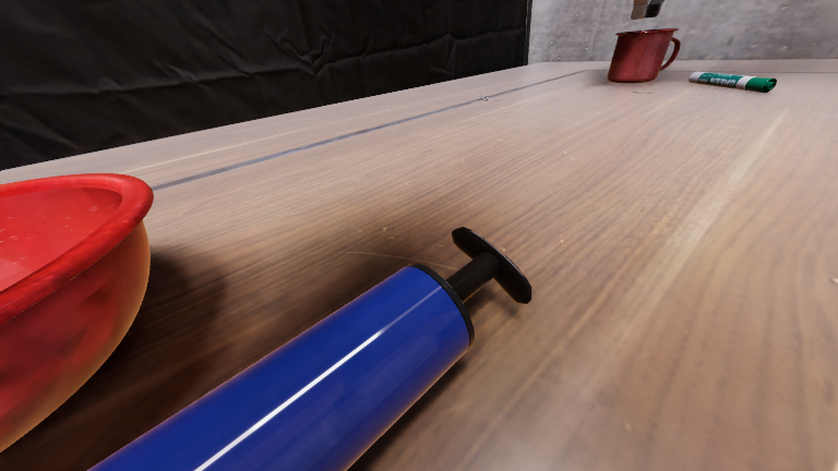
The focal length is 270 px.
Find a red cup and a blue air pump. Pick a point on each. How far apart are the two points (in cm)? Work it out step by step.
Red cup: pixel (629, 53), depth ≈ 49.6 cm
Blue air pump: pixel (303, 399), depth ≈ 6.0 cm
Offset across the image ≈ 54.7 cm
Depth offset = 49.6 - 6.0 = 43.6 cm
Distance = sqrt(offset across the image^2 + depth offset^2) = sqrt(54.7^2 + 43.6^2) = 70.0 cm
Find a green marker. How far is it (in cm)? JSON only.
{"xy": [695, 77], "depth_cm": 46.3}
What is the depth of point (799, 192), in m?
0.173
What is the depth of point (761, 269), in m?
0.124
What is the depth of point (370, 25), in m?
0.583
